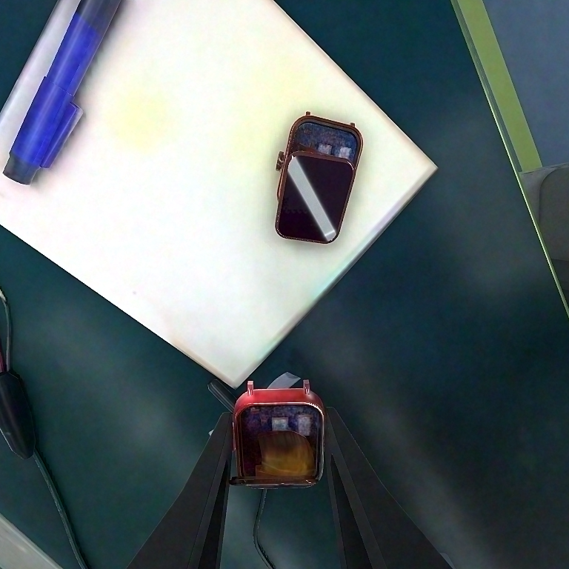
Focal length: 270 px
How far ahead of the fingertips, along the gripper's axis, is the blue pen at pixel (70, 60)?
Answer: 0.091 m from the fingertips.
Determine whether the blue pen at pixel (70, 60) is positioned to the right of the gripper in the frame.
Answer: No.
